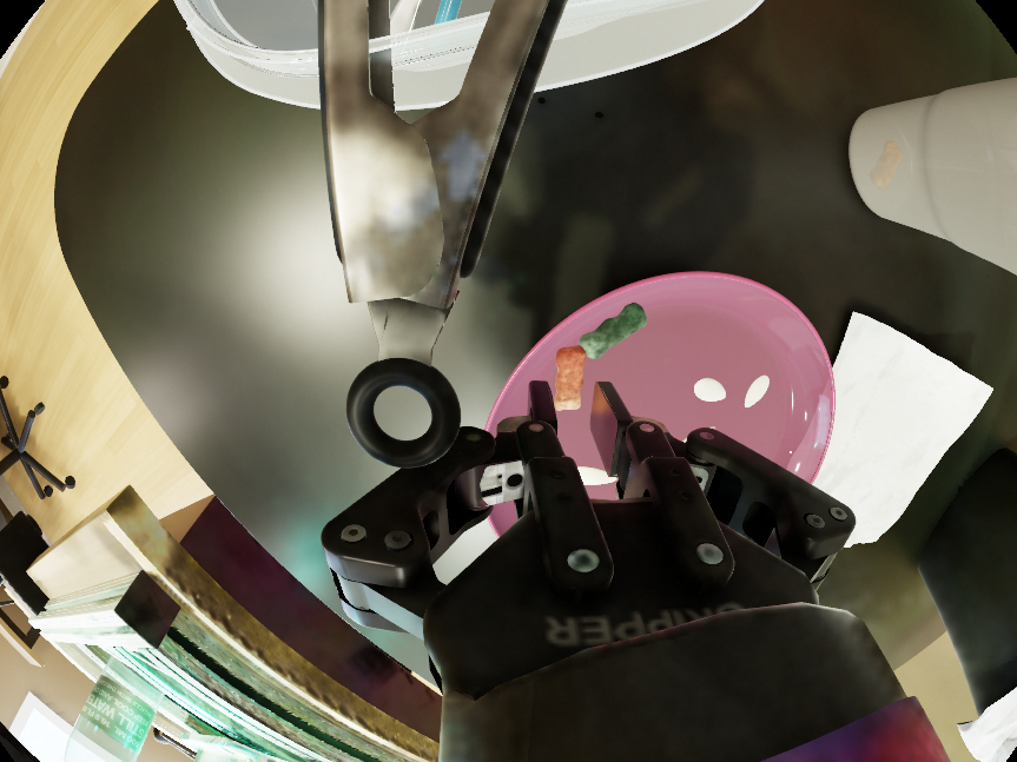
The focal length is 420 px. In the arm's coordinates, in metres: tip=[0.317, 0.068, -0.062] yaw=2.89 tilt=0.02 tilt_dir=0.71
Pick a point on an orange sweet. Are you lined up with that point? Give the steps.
Orange sweet: pixel (566, 393)
Going straight down, the gripper lands at: (565, 394)
Gap right in the image ≈ 0.000 m
Gap up in the image ≈ 0.000 m
Image right, in the arm's axes = (cos(yaw), sin(yaw)) = (cos(2.89), sin(2.89)) = (-0.969, 0.249)
Image up, in the arm's axes = (-sin(yaw), cos(yaw)) = (-0.249, -0.969)
Move = gap right × image right + gap up × image up = 0.000 × (-0.969, 0.249) + 0.000 × (-0.249, -0.969) = (0.000, 0.000) m
New position = tip + move = (0.317, 0.068) + (0.000, 0.000) = (0.317, 0.068) m
Distance to move = √(0.000² + 0.000²) = 0.000 m
Lined up (within 0.02 m)? 0.000 < 0.02, so yes
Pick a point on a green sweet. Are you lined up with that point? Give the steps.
Green sweet: pixel (626, 326)
Going straight down, the gripper lands at: (565, 394)
Gap right in the image ≈ 0.022 m
Gap up in the image ≈ 0.031 m
Image right, in the arm's axes = (cos(yaw), sin(yaw)) = (cos(2.89), sin(2.89)) = (-0.969, 0.249)
Image up, in the arm's axes = (-sin(yaw), cos(yaw)) = (-0.249, -0.969)
Move = gap right × image right + gap up × image up = 0.022 × (-0.969, 0.249) + 0.031 × (-0.249, -0.969) = (-0.029, -0.025) m
New position = tip + move = (0.317, 0.068) + (-0.029, -0.025) = (0.288, 0.043) m
Distance to move = √((-0.029)² + (-0.025)²) = 0.038 m
Lined up (within 0.02 m)? 0.038 ≥ 0.02, so no
